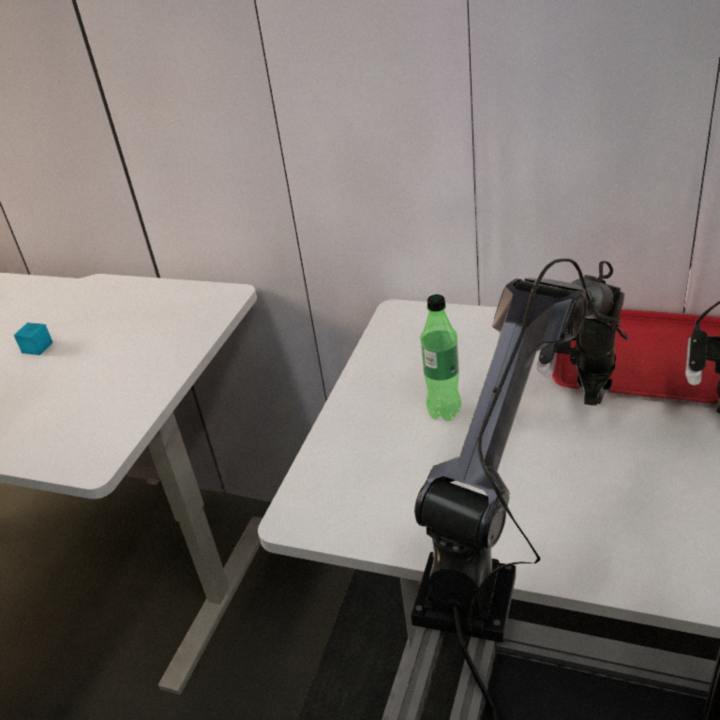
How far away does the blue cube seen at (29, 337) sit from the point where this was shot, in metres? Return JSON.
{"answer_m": 1.69}

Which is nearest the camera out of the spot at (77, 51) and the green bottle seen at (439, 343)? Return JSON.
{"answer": "green bottle seen at (439, 343)"}

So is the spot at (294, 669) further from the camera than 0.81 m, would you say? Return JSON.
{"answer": true}

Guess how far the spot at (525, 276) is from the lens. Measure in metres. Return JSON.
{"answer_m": 1.62}

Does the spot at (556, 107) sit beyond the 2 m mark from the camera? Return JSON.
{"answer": false}

